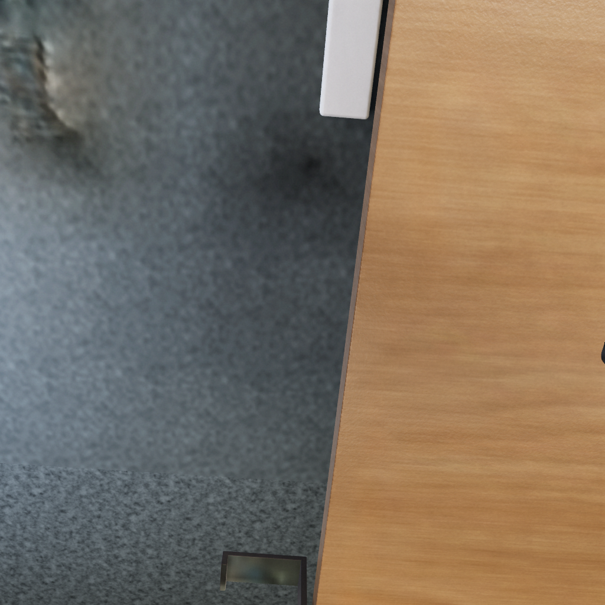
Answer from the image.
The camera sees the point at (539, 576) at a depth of 29.5 cm.
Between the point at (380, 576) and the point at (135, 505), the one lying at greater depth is the point at (135, 505).
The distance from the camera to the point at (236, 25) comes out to 76.2 cm.
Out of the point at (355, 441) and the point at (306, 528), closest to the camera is the point at (355, 441).
